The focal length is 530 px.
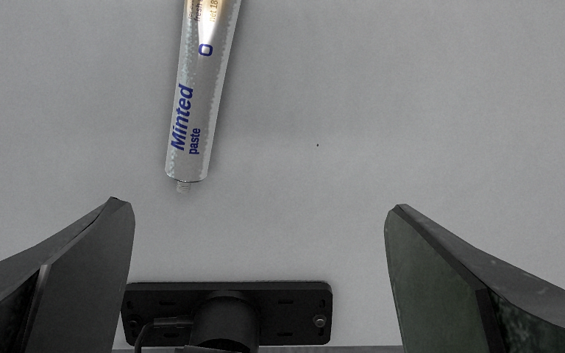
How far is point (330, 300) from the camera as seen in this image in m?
0.492

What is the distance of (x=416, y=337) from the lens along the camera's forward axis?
0.123 meters

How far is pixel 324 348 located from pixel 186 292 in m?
1.163

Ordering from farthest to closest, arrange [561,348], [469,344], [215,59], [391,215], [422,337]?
[215,59], [391,215], [422,337], [469,344], [561,348]

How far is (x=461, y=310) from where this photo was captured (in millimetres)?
95

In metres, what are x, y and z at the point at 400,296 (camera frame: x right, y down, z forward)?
(0.030, 0.031, 0.135)

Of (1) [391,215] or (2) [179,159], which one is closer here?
(1) [391,215]

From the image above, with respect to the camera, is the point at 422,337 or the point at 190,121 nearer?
the point at 422,337

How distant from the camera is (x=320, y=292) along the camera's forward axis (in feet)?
1.600

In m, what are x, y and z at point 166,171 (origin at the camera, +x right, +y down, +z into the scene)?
(-0.092, -0.004, 0.415)

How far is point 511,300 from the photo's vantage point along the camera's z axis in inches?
3.26

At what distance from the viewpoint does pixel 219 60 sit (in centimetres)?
37.7

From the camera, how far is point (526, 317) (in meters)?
0.077

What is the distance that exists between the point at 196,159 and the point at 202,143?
0.014 meters

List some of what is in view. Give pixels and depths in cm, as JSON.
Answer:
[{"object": "silver white toothpaste tube", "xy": [201, 23], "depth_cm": 36.4}]

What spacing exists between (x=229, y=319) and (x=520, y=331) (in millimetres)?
398

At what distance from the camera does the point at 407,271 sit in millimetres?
129

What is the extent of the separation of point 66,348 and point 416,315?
0.076 meters
